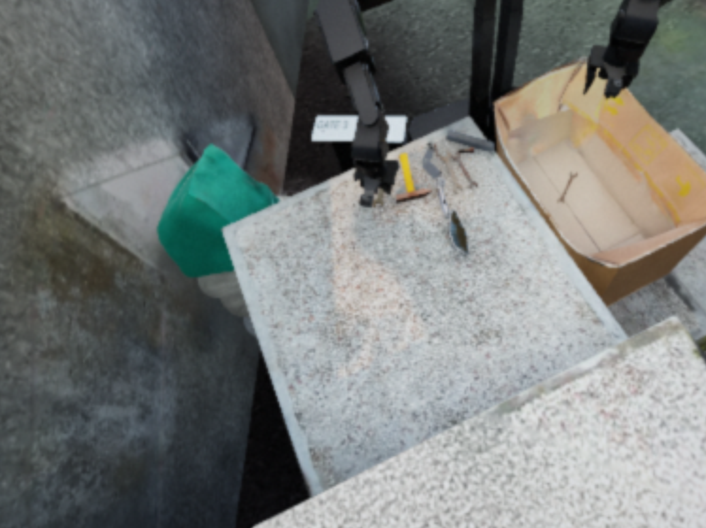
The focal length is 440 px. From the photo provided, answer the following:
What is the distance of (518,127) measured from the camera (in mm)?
1247

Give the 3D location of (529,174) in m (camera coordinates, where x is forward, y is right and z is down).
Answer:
(1.348, 0.558, -0.286)

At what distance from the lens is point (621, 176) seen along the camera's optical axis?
3.950ft

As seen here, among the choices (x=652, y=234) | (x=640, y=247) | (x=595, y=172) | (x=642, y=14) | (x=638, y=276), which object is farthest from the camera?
(x=595, y=172)

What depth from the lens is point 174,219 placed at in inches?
51.81

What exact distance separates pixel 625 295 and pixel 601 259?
0.241m

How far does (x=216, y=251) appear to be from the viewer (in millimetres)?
1403

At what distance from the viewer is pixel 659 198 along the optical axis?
1.077 metres

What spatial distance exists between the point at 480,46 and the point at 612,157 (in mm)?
590

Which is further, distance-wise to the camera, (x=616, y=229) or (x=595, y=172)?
(x=595, y=172)

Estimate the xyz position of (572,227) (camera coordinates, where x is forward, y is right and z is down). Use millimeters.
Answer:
(1244, 650, -111)

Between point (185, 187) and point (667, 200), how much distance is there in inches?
51.39

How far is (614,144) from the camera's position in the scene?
3.854 feet

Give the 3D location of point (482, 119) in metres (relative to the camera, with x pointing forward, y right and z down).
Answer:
(1.773, 0.532, -0.595)

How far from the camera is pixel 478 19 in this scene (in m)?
1.407

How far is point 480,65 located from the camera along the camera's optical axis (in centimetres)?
152.7

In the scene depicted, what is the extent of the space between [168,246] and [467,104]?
1511mm

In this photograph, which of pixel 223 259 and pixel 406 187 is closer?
pixel 406 187

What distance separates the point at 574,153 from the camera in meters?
1.344

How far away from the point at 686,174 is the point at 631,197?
0.194m

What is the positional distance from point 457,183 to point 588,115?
1.533ft

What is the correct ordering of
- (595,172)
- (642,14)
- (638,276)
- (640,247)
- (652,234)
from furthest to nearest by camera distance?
(595,172), (652,234), (638,276), (640,247), (642,14)
